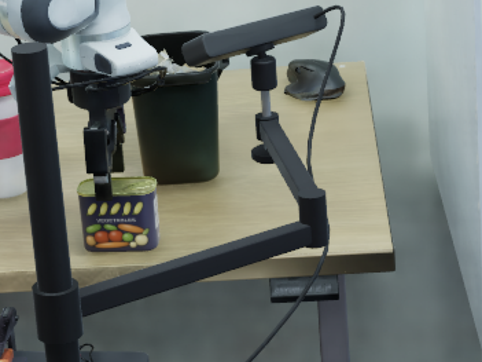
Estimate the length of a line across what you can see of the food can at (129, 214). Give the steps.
Physical size ≈ 9.7 cm
Opposite edges: (81, 216), (157, 213)
Size in the image = √((157 - 81)² + (216 - 213)²) = 76 px
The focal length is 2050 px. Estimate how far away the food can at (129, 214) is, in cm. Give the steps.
Depth = focal length × physical size / size in the image = 2050 × 9.7 / 76 = 261.6 cm
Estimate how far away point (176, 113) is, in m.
2.749
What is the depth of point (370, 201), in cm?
267.9
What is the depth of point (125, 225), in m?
2.588
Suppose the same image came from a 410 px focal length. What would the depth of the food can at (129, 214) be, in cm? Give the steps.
Depth = focal length × physical size / size in the image = 410 × 9.7 / 76 = 52.3 cm
